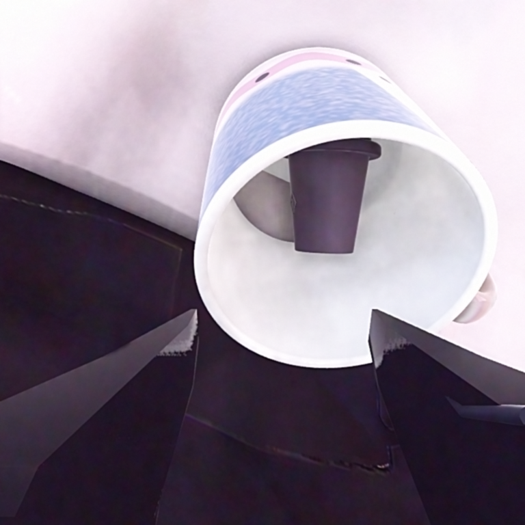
Q1. Sideways and up-down adjustment to point the claw at the coffee capsule seen at x=315, y=185?
A1. Right by 13 mm, up by 16 mm

Q2. From the fingertips, how far forward (along the gripper axis) is the coffee capsule seen at x=315, y=185?
A) 56 mm
B) 97 mm
C) 168 mm
D) 291 mm
A2. A

Q3. Please find the distance between the coffee cup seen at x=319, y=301 and the gripper's fingertips.
A) 32 mm
B) 57 mm
C) 100 mm
A3. B

